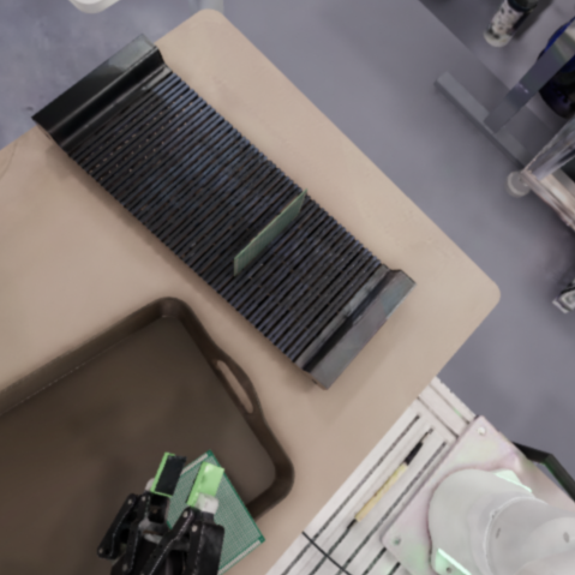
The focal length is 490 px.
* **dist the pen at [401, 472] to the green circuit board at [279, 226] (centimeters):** 42.4
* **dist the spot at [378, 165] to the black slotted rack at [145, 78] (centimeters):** 115.5
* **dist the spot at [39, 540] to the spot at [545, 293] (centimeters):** 162.6
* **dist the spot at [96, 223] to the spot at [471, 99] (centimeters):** 154.6
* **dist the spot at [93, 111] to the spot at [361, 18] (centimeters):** 150.3
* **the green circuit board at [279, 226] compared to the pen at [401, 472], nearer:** green circuit board
